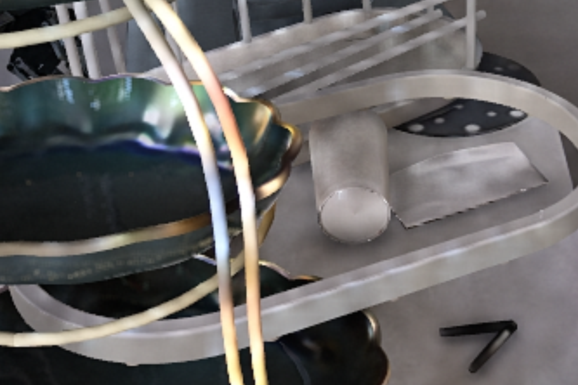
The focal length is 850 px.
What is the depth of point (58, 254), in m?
0.33
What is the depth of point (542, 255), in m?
0.68
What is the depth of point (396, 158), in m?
0.81
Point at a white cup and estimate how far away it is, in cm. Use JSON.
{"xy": [342, 198], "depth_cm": 67.6}
